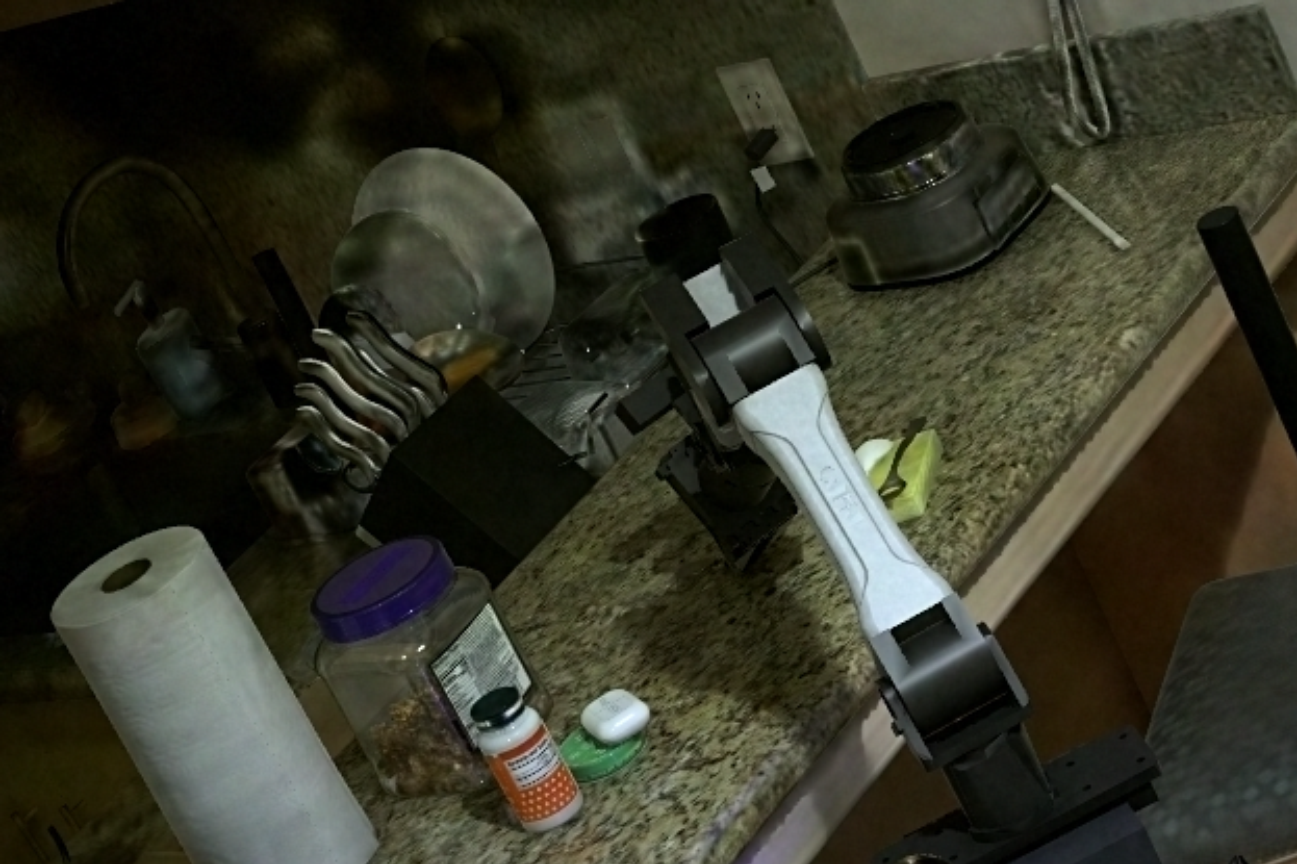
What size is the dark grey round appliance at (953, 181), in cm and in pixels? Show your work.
Real size ≈ 19.8 cm
Endpoints: (832, 242), (1026, 145)
Apparent size = √((1026 − 832)² + (242 − 145)²) = 217 px
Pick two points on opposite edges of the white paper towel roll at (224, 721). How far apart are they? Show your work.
Real size ≈ 12.9 cm
Endpoints: (139, 771), (288, 684)
Apparent size = √((288 − 139)² + (771 − 684)²) = 173 px
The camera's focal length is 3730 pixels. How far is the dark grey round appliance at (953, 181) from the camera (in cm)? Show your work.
Distance = focal length × real size / apparent size = 3730 × 19.8 / 217 = 340.3 cm
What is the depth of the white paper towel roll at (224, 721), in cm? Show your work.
Distance = focal length × real size / apparent size = 3730 × 12.9 / 173 = 278.1 cm
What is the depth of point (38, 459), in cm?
444.7
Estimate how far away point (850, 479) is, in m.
2.490
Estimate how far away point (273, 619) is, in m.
3.691
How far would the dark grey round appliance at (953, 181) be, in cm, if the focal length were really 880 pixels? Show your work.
Distance = focal length × real size / apparent size = 880 × 19.8 / 217 = 80.3 cm
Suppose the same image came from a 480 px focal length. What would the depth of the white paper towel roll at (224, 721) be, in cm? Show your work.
Distance = focal length × real size / apparent size = 480 × 12.9 / 173 = 35.8 cm
